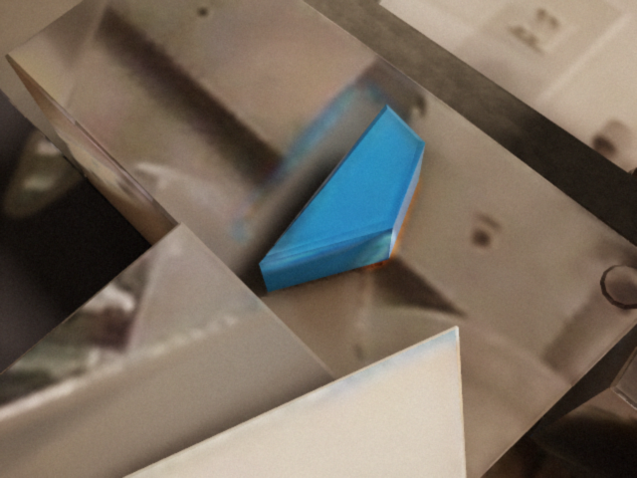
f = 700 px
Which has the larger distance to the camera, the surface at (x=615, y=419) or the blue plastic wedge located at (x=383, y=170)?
The surface at (x=615, y=419)

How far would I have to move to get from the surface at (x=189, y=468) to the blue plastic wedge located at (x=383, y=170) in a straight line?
80 millimetres

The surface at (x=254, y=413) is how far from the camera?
134 millimetres

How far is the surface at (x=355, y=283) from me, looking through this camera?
171 millimetres

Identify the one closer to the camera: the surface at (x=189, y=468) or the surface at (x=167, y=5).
The surface at (x=189, y=468)

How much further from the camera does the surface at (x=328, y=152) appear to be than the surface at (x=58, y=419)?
51 millimetres

